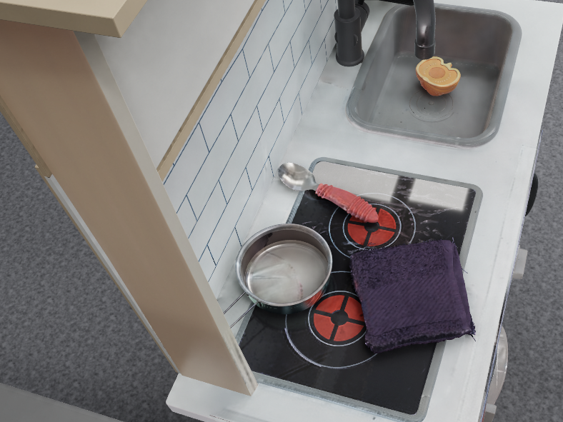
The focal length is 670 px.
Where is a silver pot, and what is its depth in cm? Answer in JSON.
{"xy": [270, 260], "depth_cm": 69.5}
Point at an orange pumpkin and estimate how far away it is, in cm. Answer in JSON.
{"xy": [438, 74], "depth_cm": 87.6}
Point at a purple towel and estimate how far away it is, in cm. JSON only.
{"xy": [398, 306], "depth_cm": 64.0}
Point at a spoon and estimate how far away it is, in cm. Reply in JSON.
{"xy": [347, 203], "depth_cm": 70.9}
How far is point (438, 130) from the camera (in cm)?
86.3
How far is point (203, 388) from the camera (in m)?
0.63
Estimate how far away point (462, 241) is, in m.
0.69
